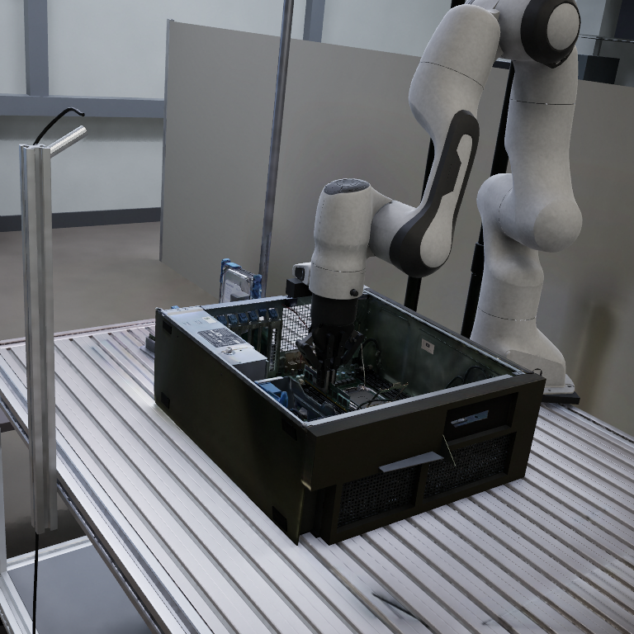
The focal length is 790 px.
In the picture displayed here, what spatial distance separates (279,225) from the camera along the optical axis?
3260 millimetres

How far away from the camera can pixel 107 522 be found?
1.042 metres

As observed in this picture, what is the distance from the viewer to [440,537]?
1.065m

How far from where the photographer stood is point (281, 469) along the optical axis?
1.020m

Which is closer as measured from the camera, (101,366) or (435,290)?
(101,366)

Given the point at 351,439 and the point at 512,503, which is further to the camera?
the point at 512,503

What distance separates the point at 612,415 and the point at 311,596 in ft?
4.616

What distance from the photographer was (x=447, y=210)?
118.6 cm

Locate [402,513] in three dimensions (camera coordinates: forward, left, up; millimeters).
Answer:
(1084, -118, -270)

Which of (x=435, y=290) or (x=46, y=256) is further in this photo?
(x=435, y=290)

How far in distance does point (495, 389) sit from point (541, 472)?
23.1cm

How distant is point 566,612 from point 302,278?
0.627 metres

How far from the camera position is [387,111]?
2.640 metres

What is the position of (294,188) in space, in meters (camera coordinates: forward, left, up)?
(3.138, 0.091, 0.512)

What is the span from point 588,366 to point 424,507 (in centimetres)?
118.7

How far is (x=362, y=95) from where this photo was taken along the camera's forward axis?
2731mm

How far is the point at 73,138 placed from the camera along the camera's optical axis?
983 millimetres
